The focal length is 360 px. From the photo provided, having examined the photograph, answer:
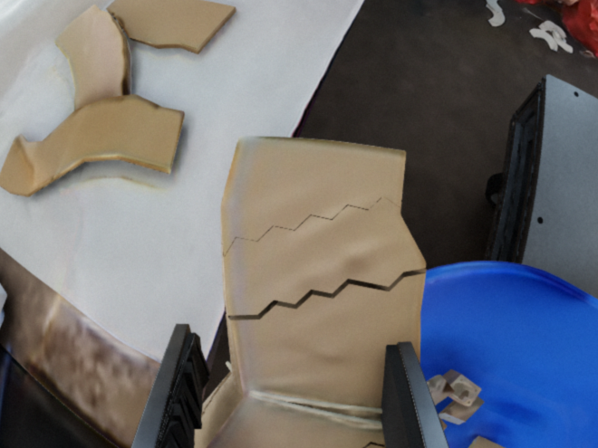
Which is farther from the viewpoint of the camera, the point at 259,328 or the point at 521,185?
the point at 521,185

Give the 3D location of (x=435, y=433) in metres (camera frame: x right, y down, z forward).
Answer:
(0.031, 0.045, 0.066)

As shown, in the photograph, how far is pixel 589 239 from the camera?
407 millimetres

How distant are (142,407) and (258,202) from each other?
148 millimetres

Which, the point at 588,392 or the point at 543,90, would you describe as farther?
the point at 543,90

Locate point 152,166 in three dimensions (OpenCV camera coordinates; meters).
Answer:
(-0.077, -0.032, 0.180)

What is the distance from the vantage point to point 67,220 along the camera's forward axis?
7.59 inches

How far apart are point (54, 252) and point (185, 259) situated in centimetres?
9.8

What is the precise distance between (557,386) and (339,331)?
0.41 metres

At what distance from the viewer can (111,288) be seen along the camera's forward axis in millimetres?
179

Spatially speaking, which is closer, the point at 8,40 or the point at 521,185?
the point at 8,40

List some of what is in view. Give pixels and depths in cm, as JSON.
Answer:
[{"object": "flat tan scrap", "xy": [166, 11], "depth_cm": 20.8}, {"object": "curved tan scrap", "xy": [87, 135], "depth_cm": 19.0}]

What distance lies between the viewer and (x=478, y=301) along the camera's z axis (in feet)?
0.90

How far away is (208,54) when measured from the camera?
7.79 inches

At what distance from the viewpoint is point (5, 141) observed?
0.724 feet

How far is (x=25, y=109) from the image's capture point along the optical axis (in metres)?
0.22

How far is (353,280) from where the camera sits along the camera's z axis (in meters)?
0.09

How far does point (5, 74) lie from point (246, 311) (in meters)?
0.32
